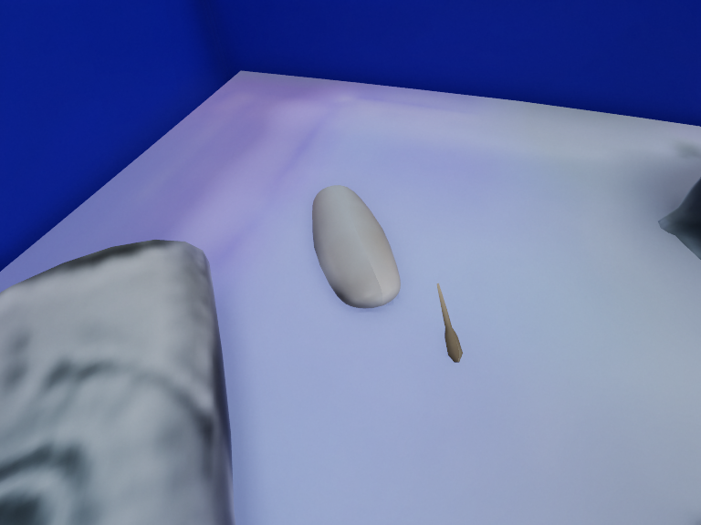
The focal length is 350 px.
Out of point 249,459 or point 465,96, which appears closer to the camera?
point 249,459

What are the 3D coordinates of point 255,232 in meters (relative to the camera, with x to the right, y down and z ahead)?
(-0.040, -0.012, 0.149)

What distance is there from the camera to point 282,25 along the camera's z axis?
22.2 cm

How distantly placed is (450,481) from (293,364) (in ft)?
0.180

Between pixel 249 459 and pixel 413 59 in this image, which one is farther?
pixel 413 59

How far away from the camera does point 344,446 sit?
0.098 metres

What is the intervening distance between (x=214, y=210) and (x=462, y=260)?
109mm

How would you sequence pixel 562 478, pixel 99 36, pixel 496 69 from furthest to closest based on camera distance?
pixel 496 69
pixel 99 36
pixel 562 478

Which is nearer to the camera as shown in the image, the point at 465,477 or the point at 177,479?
the point at 177,479

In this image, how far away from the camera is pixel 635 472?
92mm

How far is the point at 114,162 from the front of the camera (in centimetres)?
18.3

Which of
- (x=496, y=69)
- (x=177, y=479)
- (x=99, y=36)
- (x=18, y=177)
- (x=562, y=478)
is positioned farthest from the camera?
(x=496, y=69)

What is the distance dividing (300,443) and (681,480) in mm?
99

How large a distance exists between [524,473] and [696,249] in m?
0.116

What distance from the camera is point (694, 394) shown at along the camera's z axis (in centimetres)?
10.4

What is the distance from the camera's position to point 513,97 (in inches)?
8.39

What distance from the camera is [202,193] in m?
0.165

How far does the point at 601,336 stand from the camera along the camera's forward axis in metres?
0.116

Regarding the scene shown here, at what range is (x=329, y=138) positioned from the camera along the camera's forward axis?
0.193 meters

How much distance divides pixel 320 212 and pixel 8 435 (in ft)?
0.362

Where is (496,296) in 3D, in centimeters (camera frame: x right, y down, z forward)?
(5.2, 1.2, 12.6)

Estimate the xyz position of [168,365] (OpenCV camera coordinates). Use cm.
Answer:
(-4.0, 2.3, 7.7)

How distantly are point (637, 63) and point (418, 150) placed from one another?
123mm
